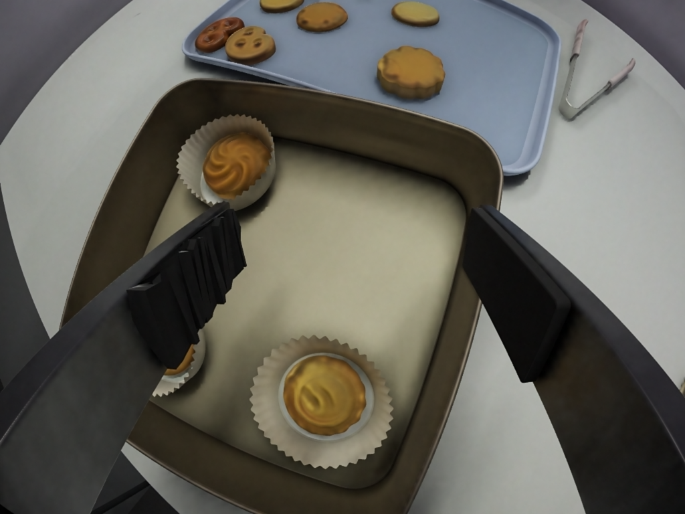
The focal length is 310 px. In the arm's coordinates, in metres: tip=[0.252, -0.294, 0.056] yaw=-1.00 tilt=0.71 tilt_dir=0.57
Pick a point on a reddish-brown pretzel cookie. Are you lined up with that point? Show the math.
Reddish-brown pretzel cookie: at (229, 25)
Where the gripper would land if lowered straight down: (355, 279)
Gap right in the image ≈ -0.113 m
Gap up in the image ≈ 0.221 m
Image right, in the arm's axes = (cos(yaw), sin(yaw)) = (cos(-1.00), sin(-1.00)) = (0.540, -0.841)
Image up, in the arm's axes = (-sin(yaw), cos(yaw)) = (0.841, 0.540)
Move = gap right × image right + gap up × image up = -0.113 × (0.540, -0.841) + 0.221 × (0.841, 0.540) = (0.125, 0.214) m
New position = tip + move = (0.252, -0.294) + (0.125, 0.214) = (0.377, -0.080) m
Length of the move = √(0.125² + 0.214²) = 0.248 m
Lined up (within 0.02 m)? 0.248 ≥ 0.02, so no
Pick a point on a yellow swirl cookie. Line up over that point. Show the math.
Yellow swirl cookie: at (333, 397)
Where the gripper would land if lowered straight down: (355, 279)
Gap right in the image ≈ -0.009 m
Gap up in the image ≈ -0.058 m
Image right, in the arm's axes = (cos(yaw), sin(yaw)) = (cos(-1.00), sin(-1.00)) = (0.540, -0.841)
Image up, in the arm's axes = (-sin(yaw), cos(yaw)) = (0.841, 0.540)
Move = gap right × image right + gap up × image up = -0.009 × (0.540, -0.841) + (-0.058) × (0.841, 0.540) = (-0.054, -0.024) m
New position = tip + move = (0.252, -0.294) + (-0.054, -0.024) = (0.198, -0.318) m
Length of the move = √((-0.054)² + (-0.024)²) = 0.059 m
Lined up already (within 0.02 m)? 0.059 ≥ 0.02, so no
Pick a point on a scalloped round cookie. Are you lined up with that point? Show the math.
Scalloped round cookie: at (417, 81)
Where the gripper would land if lowered straight down: (355, 279)
Gap right in the image ≈ 0.039 m
Gap up in the image ≈ 0.125 m
Image right, in the arm's axes = (cos(yaw), sin(yaw)) = (cos(-1.00), sin(-1.00)) = (0.540, -0.841)
Image up, in the arm's axes = (-sin(yaw), cos(yaw)) = (0.841, 0.540)
Move = gap right × image right + gap up × image up = 0.039 × (0.540, -0.841) + 0.125 × (0.841, 0.540) = (0.126, 0.035) m
New position = tip + move = (0.252, -0.294) + (0.126, 0.035) = (0.378, -0.259) m
Length of the move = √(0.126² + 0.035²) = 0.131 m
Lined up (within 0.02 m)? 0.131 ≥ 0.02, so no
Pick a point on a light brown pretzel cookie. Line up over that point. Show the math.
Light brown pretzel cookie: at (245, 52)
Where the gripper would land if lowered straight down: (355, 279)
Gap right in the image ≈ -0.086 m
Gap up in the image ≈ 0.170 m
Image right, in the arm's axes = (cos(yaw), sin(yaw)) = (cos(-1.00), sin(-1.00)) = (0.540, -0.841)
Image up, in the arm's axes = (-sin(yaw), cos(yaw)) = (0.841, 0.540)
Move = gap right × image right + gap up × image up = -0.086 × (0.540, -0.841) + 0.170 × (0.841, 0.540) = (0.097, 0.164) m
New position = tip + move = (0.252, -0.294) + (0.097, 0.164) = (0.349, -0.130) m
Length of the move = √(0.097² + 0.164²) = 0.191 m
Lined up already (within 0.02 m)? 0.191 ≥ 0.02, so no
